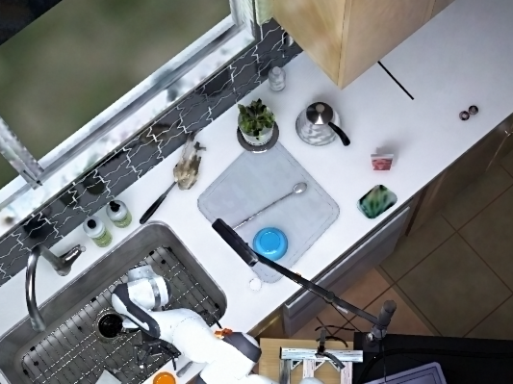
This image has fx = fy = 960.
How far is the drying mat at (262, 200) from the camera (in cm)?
329.7
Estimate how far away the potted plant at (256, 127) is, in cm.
339.3
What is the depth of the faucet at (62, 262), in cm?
314.9
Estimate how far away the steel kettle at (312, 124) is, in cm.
327.7
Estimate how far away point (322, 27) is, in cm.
263.9
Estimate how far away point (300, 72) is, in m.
3.37
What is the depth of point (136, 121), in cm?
297.7
